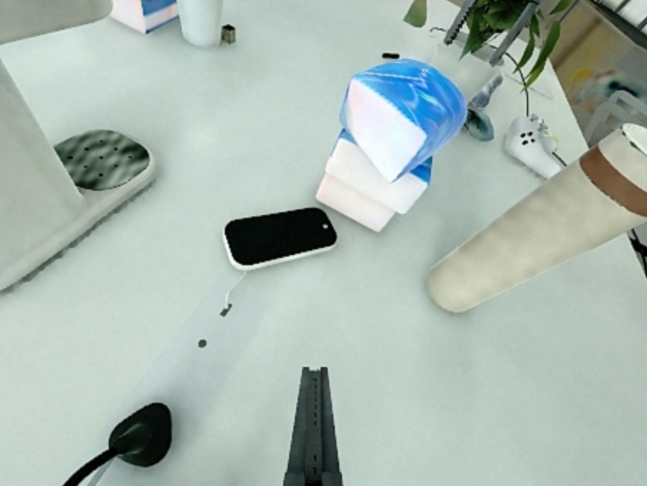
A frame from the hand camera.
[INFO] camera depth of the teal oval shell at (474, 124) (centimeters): 61.0
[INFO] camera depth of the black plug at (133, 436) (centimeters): 16.3
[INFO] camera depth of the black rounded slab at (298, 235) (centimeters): 31.5
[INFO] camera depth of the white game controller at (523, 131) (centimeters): 60.4
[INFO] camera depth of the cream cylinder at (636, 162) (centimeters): 17.6
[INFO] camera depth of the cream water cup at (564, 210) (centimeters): 21.1
